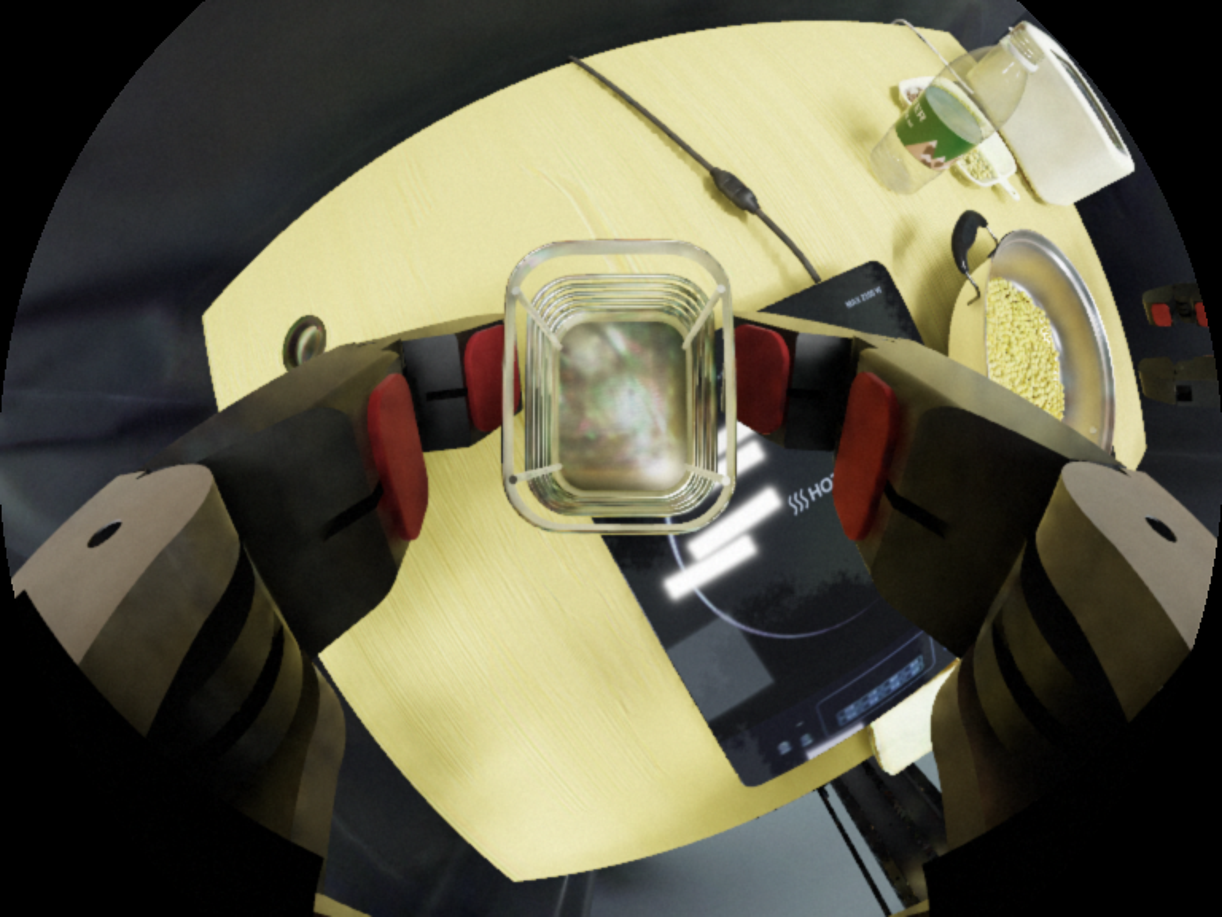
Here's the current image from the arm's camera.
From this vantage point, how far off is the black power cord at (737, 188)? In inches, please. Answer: The black power cord at (737, 188) sits about 10.5 inches away.
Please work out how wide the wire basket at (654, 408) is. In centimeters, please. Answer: I'd put it at 7.8 centimeters.
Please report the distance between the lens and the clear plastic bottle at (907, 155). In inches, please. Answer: 9.2 inches or so.
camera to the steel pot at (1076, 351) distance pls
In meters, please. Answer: Somewhere near 0.254 meters.
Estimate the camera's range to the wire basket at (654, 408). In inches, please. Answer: 8.7 inches, roughly.
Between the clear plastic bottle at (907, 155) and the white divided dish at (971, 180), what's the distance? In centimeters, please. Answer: 15.3 centimeters
